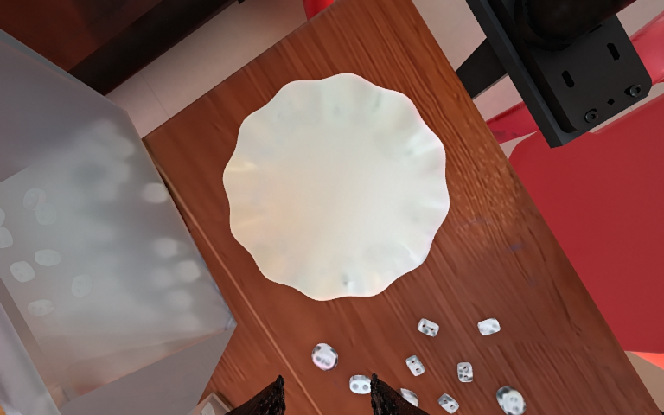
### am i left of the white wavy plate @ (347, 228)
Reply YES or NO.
YES

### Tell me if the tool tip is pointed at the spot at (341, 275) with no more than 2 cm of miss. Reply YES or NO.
NO

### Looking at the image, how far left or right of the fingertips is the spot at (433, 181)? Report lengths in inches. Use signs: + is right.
3.5

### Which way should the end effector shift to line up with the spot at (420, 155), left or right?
right

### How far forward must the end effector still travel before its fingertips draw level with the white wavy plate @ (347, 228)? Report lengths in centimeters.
9.1

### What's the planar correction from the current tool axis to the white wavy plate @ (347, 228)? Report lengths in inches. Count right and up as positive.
(0.6, 3.2)

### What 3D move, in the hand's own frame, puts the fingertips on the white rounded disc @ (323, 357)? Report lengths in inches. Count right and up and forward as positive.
(-0.3, -1.9, 4.3)

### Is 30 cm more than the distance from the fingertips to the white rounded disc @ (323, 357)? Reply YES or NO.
YES

